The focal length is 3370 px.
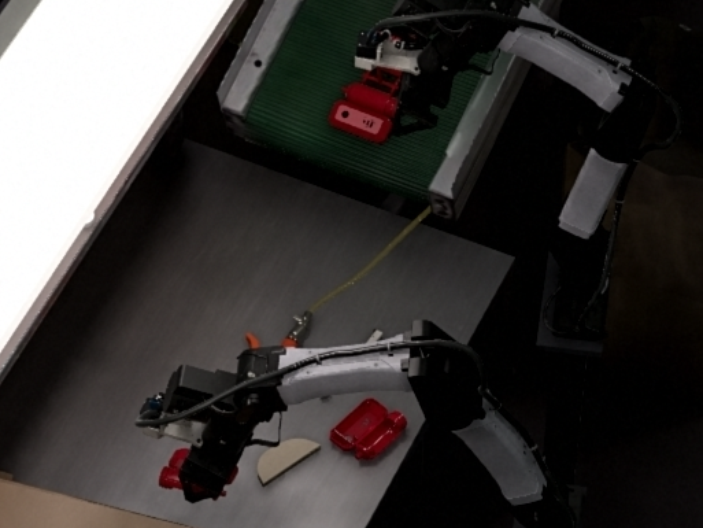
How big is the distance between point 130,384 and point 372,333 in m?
0.356

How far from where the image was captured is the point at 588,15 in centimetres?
627.0

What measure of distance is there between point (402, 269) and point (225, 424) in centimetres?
61.0

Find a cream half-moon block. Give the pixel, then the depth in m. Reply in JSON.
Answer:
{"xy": [288, 454], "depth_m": 4.720}

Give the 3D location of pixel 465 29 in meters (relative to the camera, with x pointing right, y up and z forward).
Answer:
(0.152, 0.314, 4.507)

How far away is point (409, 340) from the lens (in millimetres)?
4313

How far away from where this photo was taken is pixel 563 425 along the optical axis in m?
5.126

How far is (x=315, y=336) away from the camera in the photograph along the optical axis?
191.54 inches

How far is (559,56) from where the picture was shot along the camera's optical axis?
4522 mm

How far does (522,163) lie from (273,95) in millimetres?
1135

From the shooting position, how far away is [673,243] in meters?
5.386

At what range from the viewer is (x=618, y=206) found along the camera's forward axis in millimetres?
4734

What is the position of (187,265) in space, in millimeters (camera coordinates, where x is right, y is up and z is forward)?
(-242, -2, 4946)

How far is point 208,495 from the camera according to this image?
450.0cm
